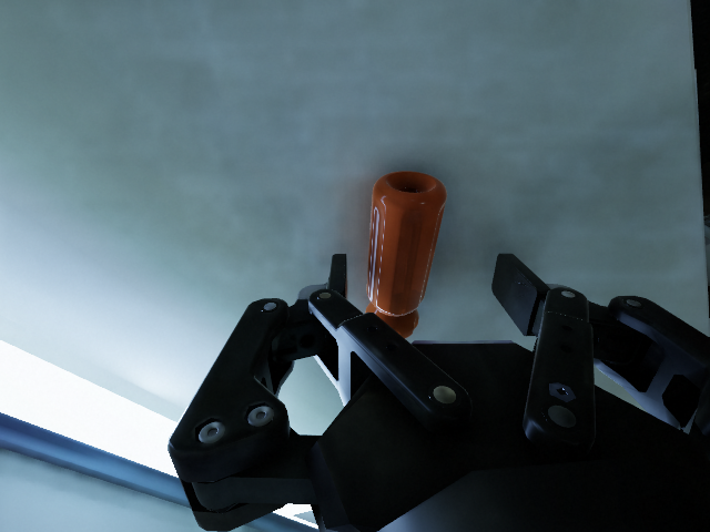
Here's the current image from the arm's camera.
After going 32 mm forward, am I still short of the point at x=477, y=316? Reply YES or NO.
NO.

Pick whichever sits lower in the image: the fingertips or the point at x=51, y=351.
The point at x=51, y=351.

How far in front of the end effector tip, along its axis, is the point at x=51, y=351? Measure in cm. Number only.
2.3

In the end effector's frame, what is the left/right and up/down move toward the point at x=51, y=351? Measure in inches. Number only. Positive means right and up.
(-9.5, -3.1)

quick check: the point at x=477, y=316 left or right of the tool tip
right

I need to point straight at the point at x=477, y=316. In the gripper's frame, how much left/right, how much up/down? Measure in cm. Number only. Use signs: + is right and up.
(4.4, -4.4)

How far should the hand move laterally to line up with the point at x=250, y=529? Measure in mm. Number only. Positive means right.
-125

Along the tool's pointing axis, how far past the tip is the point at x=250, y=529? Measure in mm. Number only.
7

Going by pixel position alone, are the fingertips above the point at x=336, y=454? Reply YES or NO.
YES.

